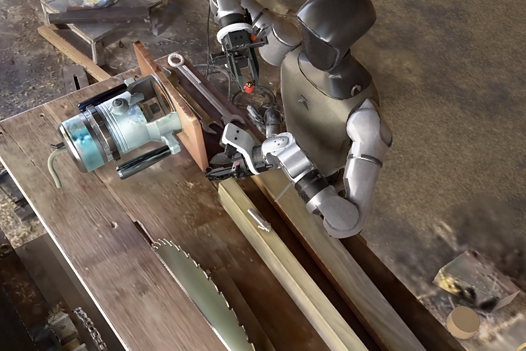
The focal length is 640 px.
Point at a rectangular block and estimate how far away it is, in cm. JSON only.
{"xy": [475, 285], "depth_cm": 216.2}
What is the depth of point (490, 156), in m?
2.681
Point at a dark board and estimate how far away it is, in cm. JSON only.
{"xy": [67, 21], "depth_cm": 263.2}
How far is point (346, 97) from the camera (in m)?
1.231
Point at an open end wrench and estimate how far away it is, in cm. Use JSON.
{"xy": [205, 117], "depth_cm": 145.6}
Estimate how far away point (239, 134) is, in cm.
125.2
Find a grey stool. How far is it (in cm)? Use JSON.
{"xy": [81, 38], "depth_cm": 266.3}
